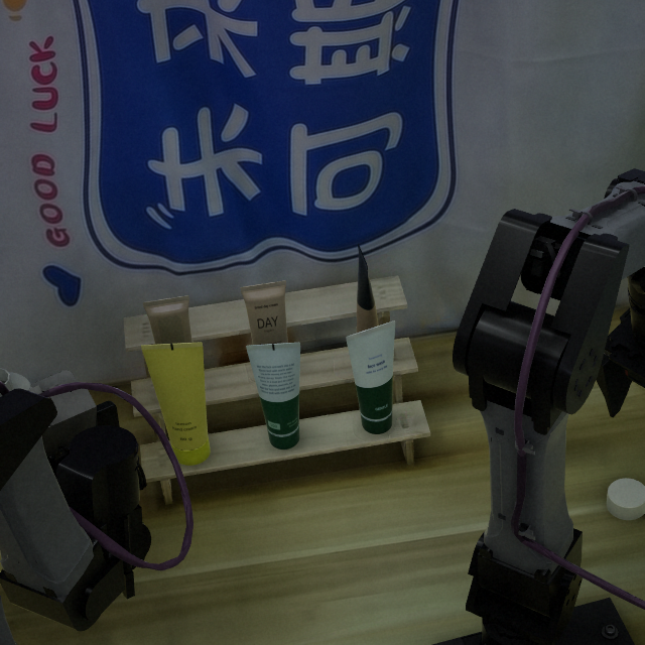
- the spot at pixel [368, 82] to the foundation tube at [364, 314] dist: 0.23 m.
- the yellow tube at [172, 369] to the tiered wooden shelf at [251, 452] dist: 0.14 m.
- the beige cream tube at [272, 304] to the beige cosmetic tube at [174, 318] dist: 0.10 m.
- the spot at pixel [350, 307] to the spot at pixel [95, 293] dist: 0.27 m.
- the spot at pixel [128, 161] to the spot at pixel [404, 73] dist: 0.29 m.
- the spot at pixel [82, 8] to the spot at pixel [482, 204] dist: 0.47 m.
